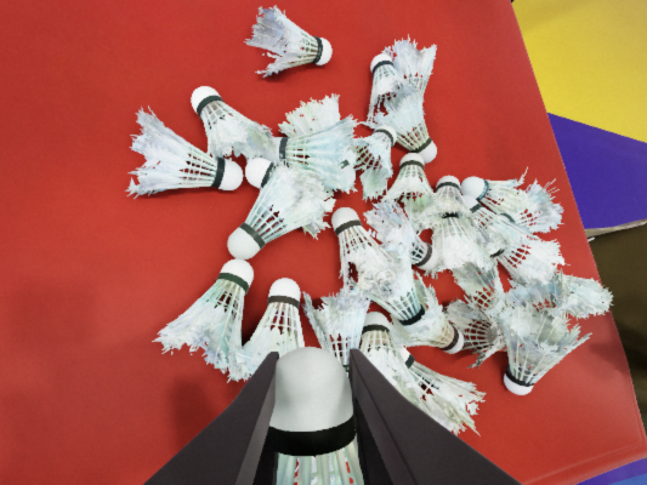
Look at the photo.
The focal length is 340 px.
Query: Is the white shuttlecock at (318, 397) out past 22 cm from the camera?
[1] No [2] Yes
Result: 1
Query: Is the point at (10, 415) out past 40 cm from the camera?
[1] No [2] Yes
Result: 1
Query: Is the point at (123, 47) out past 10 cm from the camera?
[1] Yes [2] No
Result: 1
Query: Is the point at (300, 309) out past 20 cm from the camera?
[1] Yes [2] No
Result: 1
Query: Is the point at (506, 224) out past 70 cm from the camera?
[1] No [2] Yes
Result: 1
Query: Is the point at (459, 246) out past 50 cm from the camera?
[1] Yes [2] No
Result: 2
